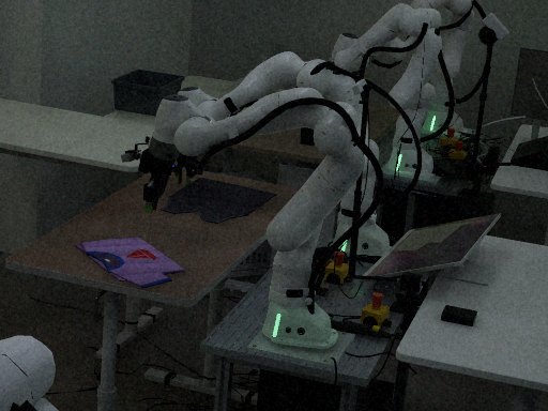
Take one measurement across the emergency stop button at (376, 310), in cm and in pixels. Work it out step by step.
Physical size ~ 8.8 cm
Endpoints: (361, 310), (389, 310)
Size in pixels = 389 - 361 = 28 px
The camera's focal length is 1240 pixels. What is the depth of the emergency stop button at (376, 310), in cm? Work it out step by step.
Distance from the camera = focal length * physical size / size in pixels = 1240 * 8.8 / 28 = 389.7 cm
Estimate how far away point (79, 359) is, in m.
5.079
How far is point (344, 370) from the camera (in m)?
3.526
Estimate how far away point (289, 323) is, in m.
3.608
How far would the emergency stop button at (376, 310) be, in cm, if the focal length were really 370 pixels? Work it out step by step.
Distance from the camera = focal length * physical size / size in pixels = 370 * 8.8 / 28 = 116.3 cm
